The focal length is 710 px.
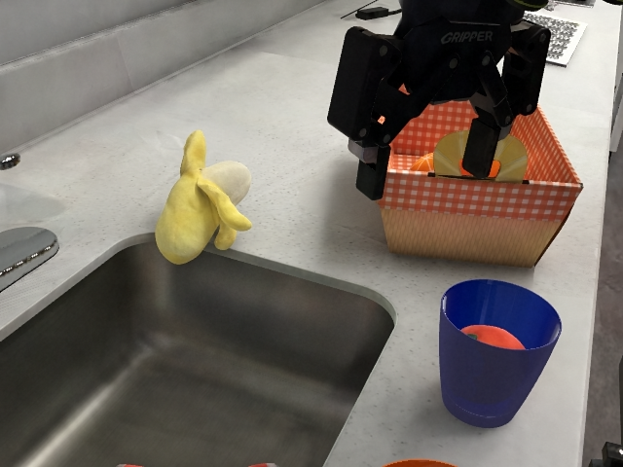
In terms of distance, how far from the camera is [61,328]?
0.614 meters

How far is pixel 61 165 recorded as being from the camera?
0.779m

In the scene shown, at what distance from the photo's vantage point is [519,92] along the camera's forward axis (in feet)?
1.552

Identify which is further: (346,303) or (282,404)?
(282,404)

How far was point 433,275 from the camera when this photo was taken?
2.089 feet

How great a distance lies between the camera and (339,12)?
1528 millimetres

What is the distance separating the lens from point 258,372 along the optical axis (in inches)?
28.01

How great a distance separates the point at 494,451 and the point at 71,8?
70.4 cm

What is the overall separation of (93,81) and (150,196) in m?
0.259

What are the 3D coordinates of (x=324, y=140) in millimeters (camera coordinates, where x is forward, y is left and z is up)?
(894, -17, 117)

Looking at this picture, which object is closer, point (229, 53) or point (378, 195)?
point (378, 195)

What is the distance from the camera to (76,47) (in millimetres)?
858

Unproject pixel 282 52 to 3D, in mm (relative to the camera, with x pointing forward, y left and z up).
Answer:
(1229, 50, 315)

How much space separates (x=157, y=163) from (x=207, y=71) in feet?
1.154

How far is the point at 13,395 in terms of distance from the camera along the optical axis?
1.883 ft

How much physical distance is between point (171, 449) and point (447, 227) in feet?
1.042

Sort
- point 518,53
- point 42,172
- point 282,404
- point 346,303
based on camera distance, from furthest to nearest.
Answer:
1. point 42,172
2. point 282,404
3. point 346,303
4. point 518,53
